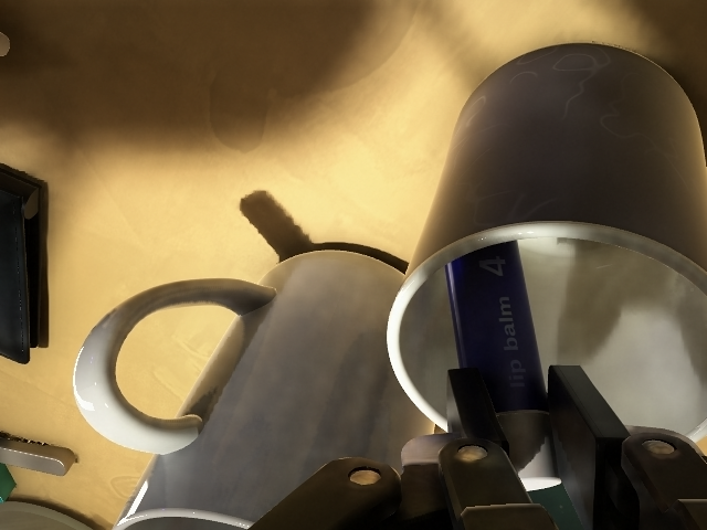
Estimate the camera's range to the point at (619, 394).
The camera is 0.194 m from the point at (619, 394).

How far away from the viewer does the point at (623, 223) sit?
I'd say 0.143 m.

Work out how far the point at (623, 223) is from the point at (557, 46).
approx 0.087 m

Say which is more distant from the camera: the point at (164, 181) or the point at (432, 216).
The point at (164, 181) is deeper.

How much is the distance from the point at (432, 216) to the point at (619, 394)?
It's about 0.070 m.

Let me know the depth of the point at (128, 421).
Close to 0.201 m.

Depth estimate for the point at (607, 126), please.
About 0.174 m from the camera.

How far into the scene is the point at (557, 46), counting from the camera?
0.210 m or so.

